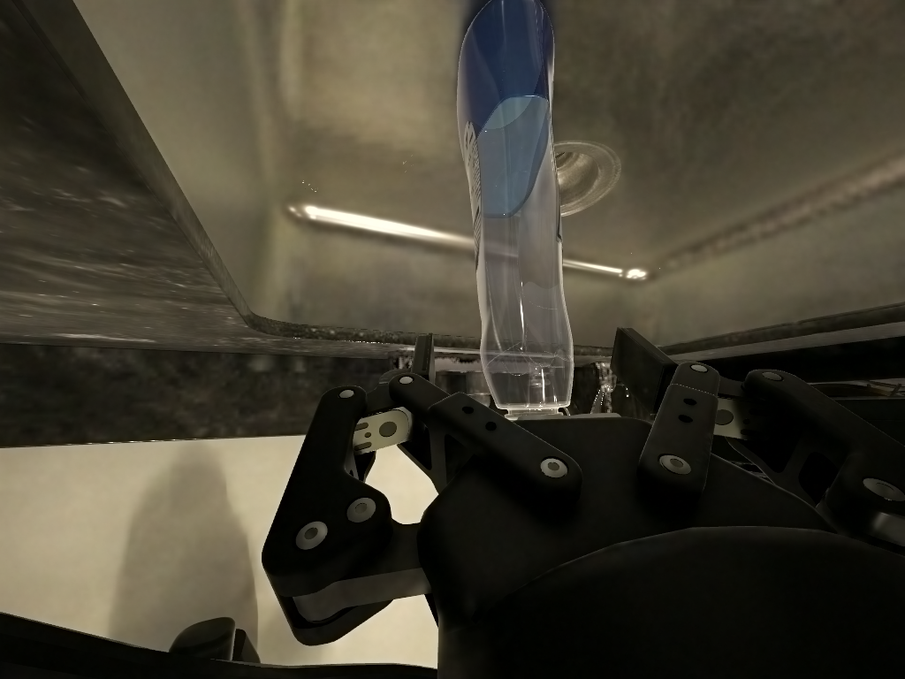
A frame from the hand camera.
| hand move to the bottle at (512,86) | Left by 0.5cm; up by 11.3cm; forward by 4.0cm. |
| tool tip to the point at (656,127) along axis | 15.7cm. |
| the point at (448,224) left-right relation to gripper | Left. |
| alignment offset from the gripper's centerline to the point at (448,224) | Left by 3.4cm; up by 2.7cm. |
